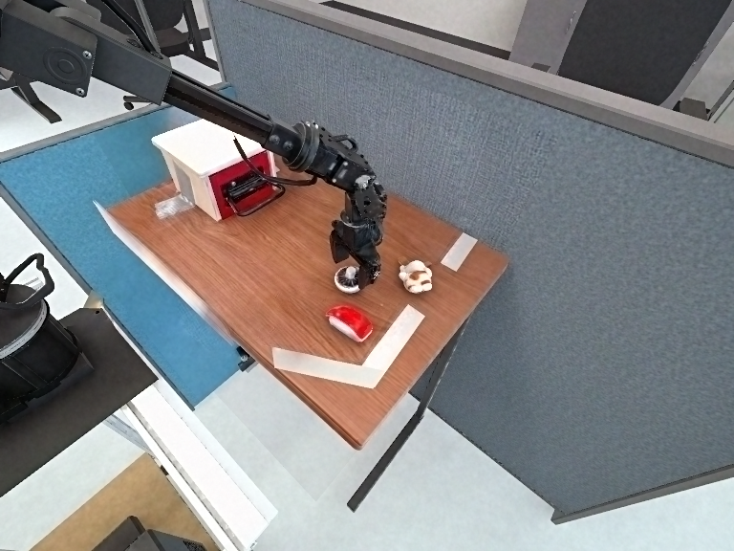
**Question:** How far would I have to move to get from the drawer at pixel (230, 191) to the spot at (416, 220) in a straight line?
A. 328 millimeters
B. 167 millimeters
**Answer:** A

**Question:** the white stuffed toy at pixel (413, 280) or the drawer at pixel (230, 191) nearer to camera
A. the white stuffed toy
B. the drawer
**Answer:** A

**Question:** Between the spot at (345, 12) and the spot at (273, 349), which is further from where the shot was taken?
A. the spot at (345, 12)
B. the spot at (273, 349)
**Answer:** A

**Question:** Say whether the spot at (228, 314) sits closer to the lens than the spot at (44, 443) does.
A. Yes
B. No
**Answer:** B

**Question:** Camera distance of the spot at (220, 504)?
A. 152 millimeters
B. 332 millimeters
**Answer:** B

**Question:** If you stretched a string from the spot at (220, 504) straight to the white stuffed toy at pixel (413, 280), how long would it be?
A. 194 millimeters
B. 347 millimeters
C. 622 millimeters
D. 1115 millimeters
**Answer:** B

